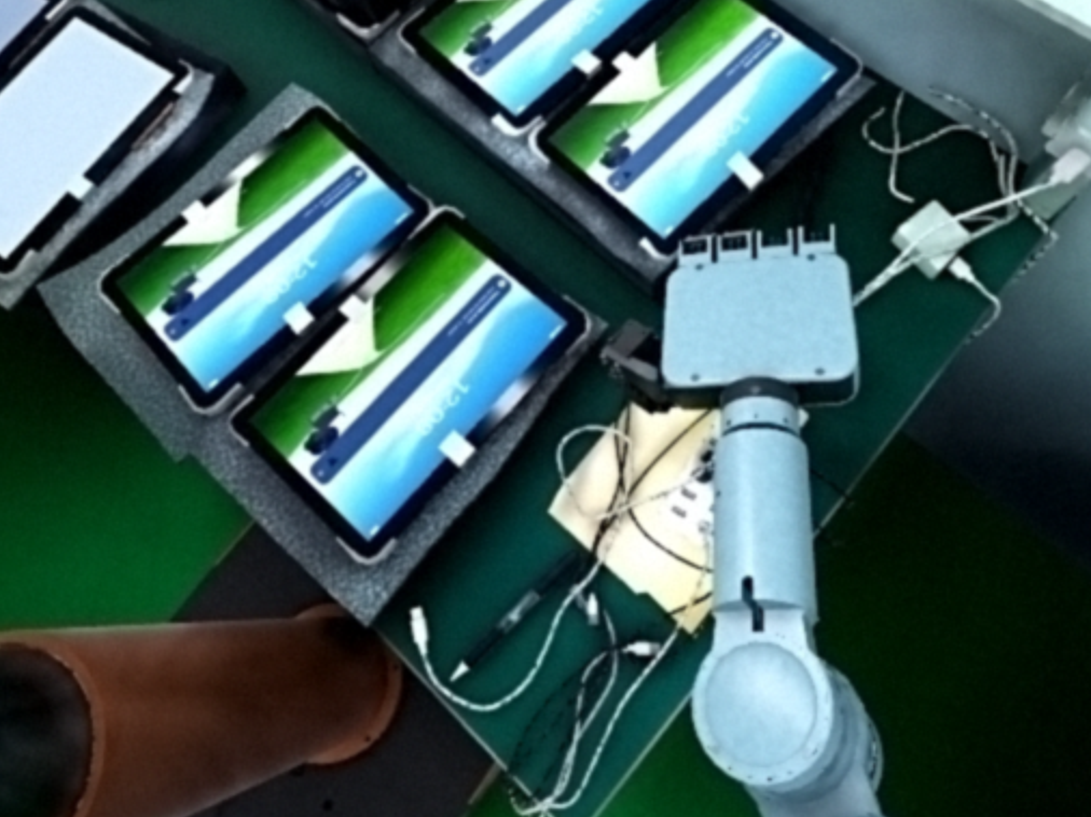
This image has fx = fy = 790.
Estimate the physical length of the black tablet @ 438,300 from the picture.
Approx. 24.2 centimeters
